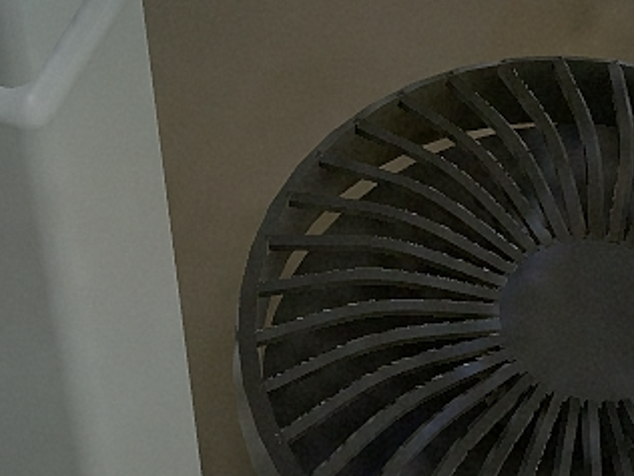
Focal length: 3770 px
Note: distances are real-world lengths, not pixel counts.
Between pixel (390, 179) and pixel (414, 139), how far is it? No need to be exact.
5 cm
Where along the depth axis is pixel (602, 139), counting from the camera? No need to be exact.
119 cm
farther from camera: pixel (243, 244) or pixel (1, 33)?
pixel (243, 244)
